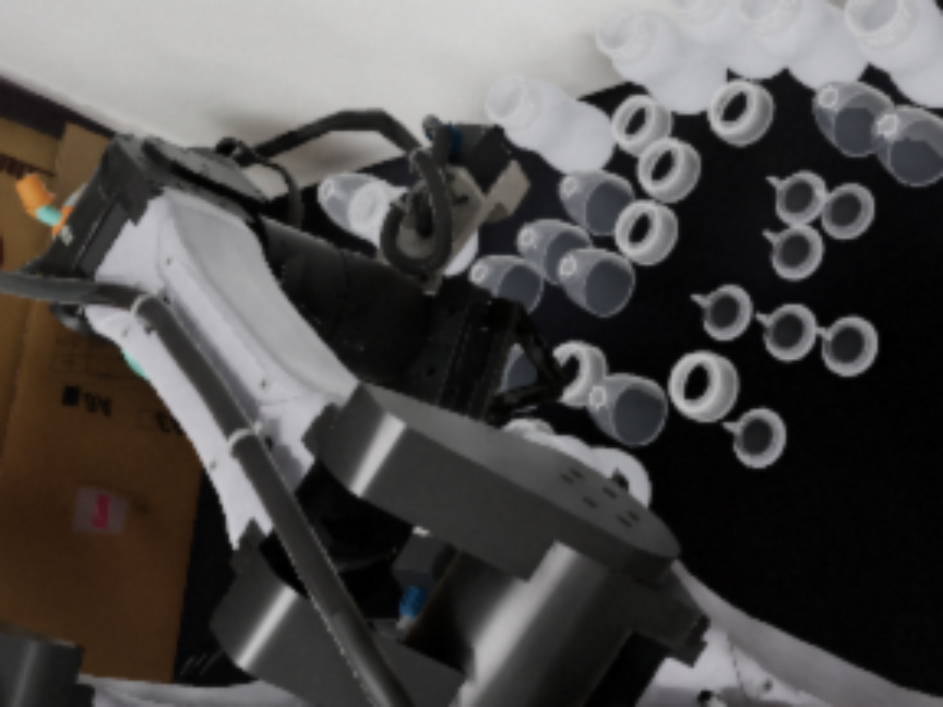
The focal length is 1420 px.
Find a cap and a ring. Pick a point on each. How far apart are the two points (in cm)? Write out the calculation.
Cap: at (636, 407), depth ~ 90.7 cm
Ring: at (702, 407), depth ~ 88.5 cm
Difference across the image ~ 3.9 cm
Depth difference = 90.7 - 88.5 = 2.2 cm
Total distance = sqrt(difference across the image**2 + depth difference**2) = sqrt(3.9**2 + 2.2**2) = 4.5 cm
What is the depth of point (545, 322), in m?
1.021
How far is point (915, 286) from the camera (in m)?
0.840
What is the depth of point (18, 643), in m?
0.610
